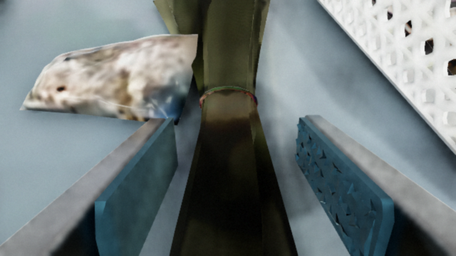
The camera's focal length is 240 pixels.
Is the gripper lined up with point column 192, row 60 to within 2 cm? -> no
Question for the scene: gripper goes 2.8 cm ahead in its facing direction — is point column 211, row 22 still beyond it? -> yes
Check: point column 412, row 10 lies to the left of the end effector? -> no
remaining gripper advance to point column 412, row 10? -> Around 1.9 cm to go.
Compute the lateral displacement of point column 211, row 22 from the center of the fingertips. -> From here, 1.1 cm left.
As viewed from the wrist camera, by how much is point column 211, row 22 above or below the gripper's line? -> Nudge it 4.6 cm up.
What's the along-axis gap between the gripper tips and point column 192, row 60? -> 3.6 cm or so.
